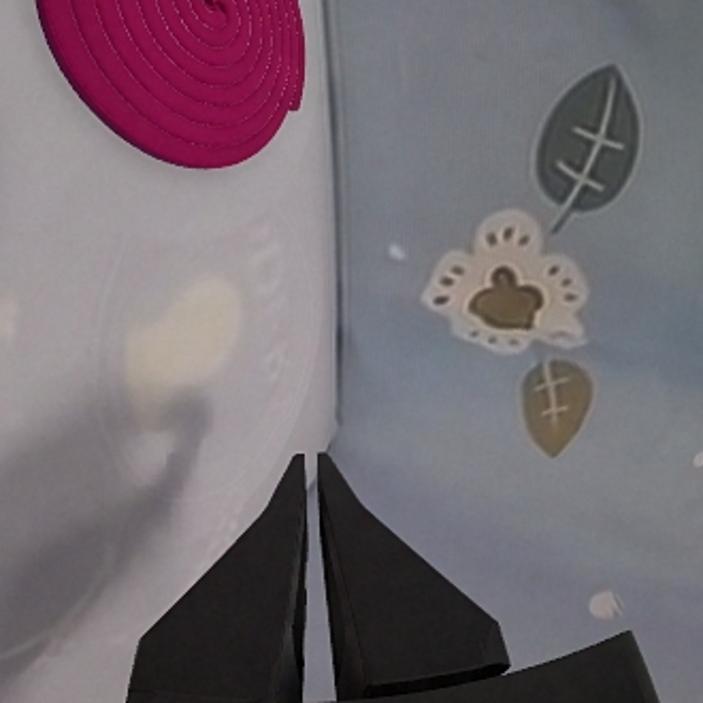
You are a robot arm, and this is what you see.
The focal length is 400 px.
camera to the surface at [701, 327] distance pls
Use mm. 155
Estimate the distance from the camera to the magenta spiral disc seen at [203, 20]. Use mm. 90
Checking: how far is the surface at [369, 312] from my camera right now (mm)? 234
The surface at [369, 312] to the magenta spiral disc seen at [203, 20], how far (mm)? 175
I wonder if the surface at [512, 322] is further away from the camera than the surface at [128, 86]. yes
